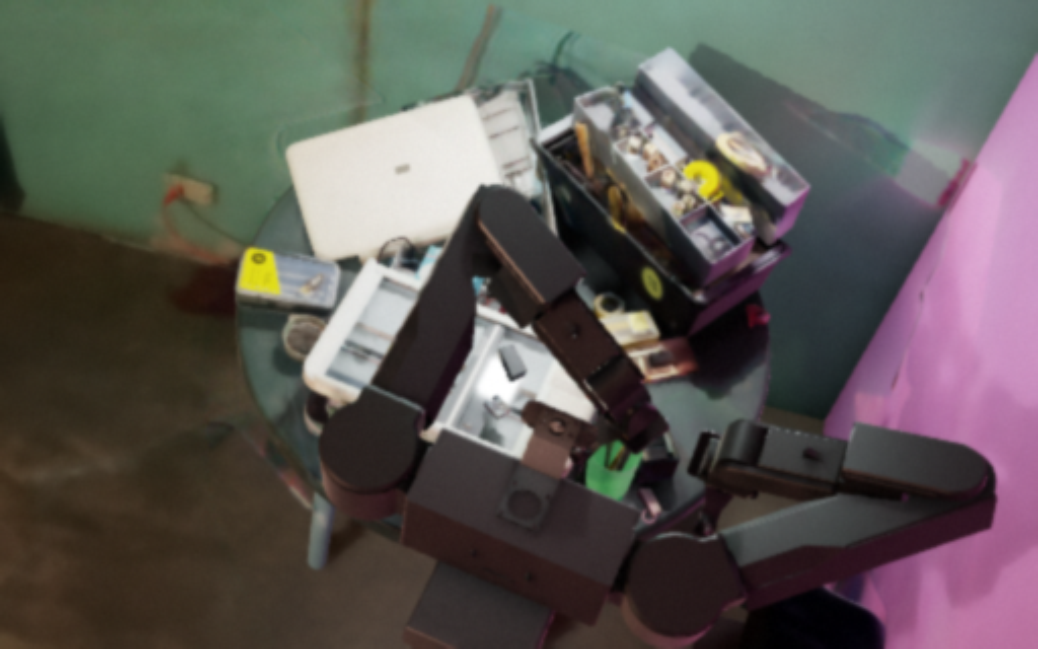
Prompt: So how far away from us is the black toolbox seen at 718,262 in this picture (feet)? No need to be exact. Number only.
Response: 8

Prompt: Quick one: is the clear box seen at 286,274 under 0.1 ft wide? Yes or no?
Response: no

